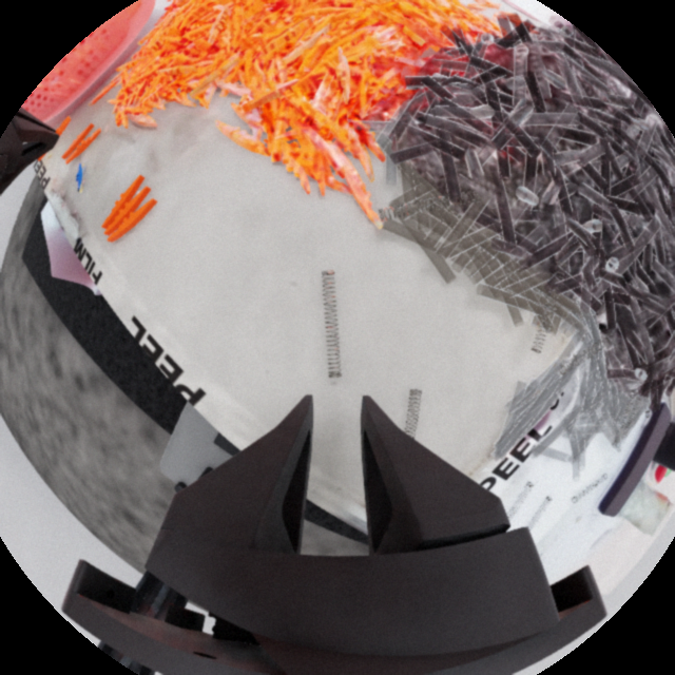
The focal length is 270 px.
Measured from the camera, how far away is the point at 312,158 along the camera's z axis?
134 millimetres

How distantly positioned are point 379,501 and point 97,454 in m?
1.616

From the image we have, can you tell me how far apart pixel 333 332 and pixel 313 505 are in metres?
1.044

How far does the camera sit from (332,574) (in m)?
0.030

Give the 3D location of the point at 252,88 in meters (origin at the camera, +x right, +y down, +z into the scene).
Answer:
(-0.055, -0.160, 0.115)

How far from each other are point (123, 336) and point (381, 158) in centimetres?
115.9

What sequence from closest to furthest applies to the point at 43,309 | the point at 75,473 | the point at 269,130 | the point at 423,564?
the point at 423,564
the point at 269,130
the point at 43,309
the point at 75,473

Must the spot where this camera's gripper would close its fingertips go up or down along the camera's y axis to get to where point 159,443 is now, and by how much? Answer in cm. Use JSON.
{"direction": "down", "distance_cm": 41.8}

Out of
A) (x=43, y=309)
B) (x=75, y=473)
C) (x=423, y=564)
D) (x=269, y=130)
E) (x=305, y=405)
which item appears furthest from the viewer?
(x=75, y=473)

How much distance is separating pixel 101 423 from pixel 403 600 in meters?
1.488

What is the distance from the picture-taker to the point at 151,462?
0.919 meters

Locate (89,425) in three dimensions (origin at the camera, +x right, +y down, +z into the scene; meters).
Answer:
(-1.258, 0.446, 0.904)

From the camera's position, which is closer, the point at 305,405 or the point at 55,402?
the point at 305,405

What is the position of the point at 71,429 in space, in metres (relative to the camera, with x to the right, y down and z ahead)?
(-1.473, 0.510, 0.908)

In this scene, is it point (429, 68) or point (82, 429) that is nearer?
point (429, 68)

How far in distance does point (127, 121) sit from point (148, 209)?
0.370 ft

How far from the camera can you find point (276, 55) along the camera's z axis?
4.51 inches

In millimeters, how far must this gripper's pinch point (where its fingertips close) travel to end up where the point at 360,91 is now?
185

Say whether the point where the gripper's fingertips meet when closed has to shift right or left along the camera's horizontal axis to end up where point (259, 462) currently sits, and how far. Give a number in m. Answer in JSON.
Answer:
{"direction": "left", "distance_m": 0.018}

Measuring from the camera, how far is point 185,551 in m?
0.030

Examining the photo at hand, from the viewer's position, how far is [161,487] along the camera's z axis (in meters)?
0.933

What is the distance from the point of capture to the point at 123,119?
0.409 ft

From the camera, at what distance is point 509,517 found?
6.23 inches

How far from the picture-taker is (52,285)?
0.829 meters

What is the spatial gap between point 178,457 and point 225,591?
89.8 centimetres

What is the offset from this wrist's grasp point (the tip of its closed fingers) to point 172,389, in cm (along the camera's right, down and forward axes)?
(-62.9, 16.9, 77.0)

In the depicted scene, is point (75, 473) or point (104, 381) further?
point (75, 473)
